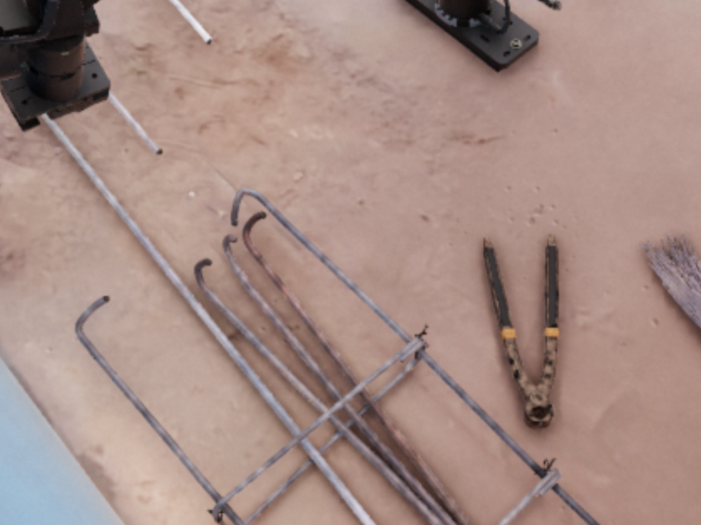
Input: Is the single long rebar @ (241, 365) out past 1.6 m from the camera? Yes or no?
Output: no
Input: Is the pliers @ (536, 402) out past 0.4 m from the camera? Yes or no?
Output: yes
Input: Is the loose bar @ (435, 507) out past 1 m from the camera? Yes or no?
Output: no
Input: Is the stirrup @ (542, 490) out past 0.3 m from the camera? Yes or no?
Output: yes
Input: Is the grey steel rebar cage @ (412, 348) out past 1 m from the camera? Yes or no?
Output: no
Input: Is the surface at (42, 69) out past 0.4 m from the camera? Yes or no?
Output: yes
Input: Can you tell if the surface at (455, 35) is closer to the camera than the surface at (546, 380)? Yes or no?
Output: no
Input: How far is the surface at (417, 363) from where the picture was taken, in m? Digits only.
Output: 0.939
